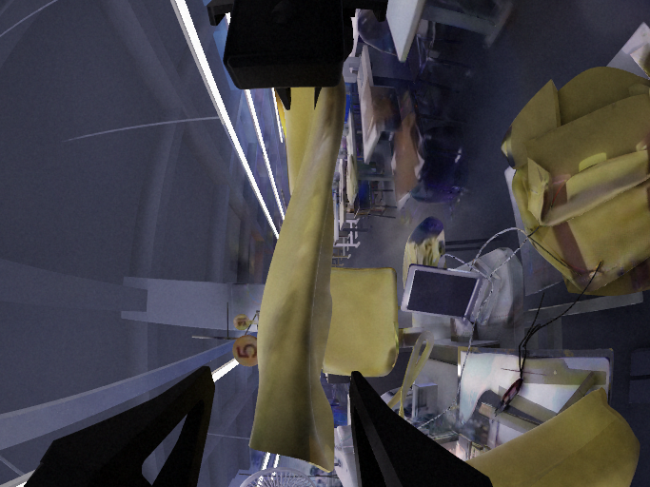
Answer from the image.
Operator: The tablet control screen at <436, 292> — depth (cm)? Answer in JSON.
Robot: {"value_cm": 76.1}
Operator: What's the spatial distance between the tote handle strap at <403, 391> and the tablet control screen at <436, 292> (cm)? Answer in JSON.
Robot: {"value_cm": 48.7}
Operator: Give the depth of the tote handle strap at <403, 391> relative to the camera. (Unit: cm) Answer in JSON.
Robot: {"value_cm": 32.3}
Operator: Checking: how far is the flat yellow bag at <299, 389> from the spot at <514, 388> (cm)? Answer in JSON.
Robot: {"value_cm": 52.5}
